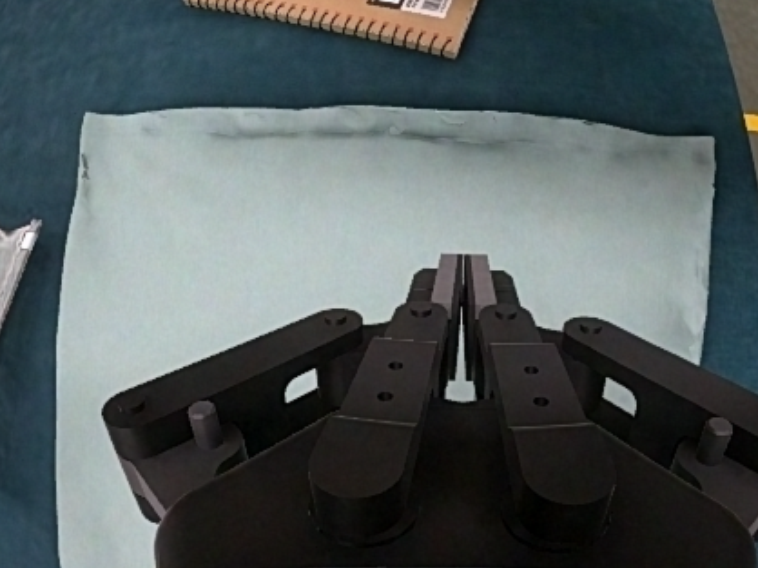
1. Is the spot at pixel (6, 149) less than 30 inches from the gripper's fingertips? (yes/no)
yes
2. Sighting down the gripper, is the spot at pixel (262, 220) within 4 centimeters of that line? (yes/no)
no
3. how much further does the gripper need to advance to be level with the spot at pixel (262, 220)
12.0 centimeters
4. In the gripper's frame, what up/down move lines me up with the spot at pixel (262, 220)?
down: 1.5 centimeters
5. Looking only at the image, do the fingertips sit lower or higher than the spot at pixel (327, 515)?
higher
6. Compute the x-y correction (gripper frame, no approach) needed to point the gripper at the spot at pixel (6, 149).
left: 35.6 centimeters; up: 2.9 centimeters
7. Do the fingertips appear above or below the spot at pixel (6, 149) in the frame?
below
